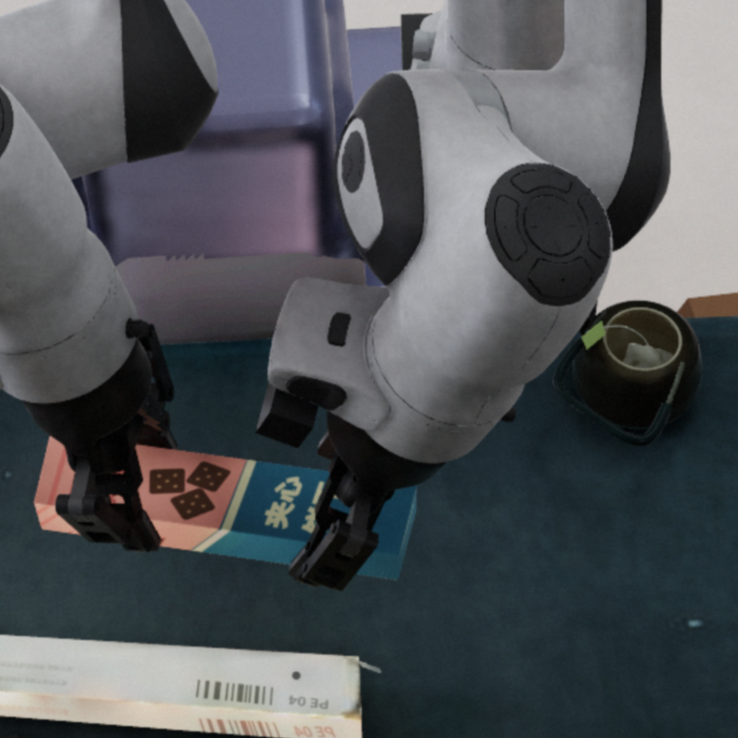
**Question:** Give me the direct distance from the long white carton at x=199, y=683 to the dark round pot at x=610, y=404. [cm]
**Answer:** Close to 36 centimetres.

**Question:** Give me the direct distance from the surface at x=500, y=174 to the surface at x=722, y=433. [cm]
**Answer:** Close to 53 centimetres.

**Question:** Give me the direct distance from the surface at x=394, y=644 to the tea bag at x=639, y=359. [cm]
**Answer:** Close to 27 centimetres.

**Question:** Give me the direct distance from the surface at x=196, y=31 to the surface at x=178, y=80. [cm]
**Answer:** Close to 4 centimetres.

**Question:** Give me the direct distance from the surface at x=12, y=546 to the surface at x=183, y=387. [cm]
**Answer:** Close to 17 centimetres.

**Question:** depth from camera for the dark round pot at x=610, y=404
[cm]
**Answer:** It's about 143 centimetres away.

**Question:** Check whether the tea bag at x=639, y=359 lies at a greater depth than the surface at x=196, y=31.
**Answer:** yes

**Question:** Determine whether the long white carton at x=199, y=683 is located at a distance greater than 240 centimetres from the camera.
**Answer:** no

